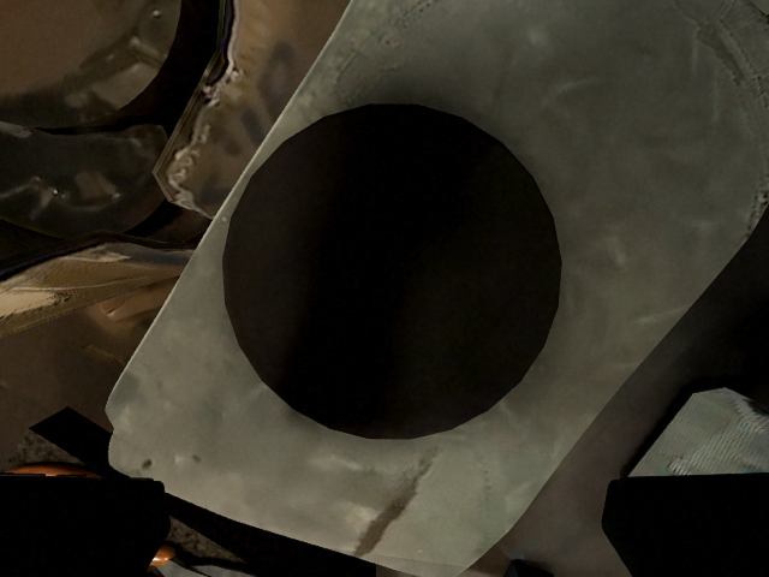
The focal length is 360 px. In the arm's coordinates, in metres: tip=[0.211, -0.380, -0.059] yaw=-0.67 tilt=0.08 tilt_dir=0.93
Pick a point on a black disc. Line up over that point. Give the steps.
Black disc: at (329, 241)
Where the gripper would land: (385, 398)
Gap right in the image: about -0.014 m
Gap up in the image: about 0.042 m
Image right, in the arm's axes = (cos(yaw), sin(yaw)) = (cos(-0.67), sin(-0.67)) = (0.784, -0.621)
Image up, in the arm's axes = (-sin(yaw), cos(yaw)) = (0.621, 0.784)
Move = gap right * image right + gap up * image up = -0.014 * (0.784, -0.621) + 0.042 * (0.621, 0.784) = (0.015, 0.042) m
Goal = tip + move = (0.211, -0.380) + (0.015, 0.042) = (0.226, -0.338) m
Length of the move = sqrt(0.015^2 + 0.042^2) = 0.045 m
Lined up to begin with (within 0.02 m)? 0.045 >= 0.02, so no
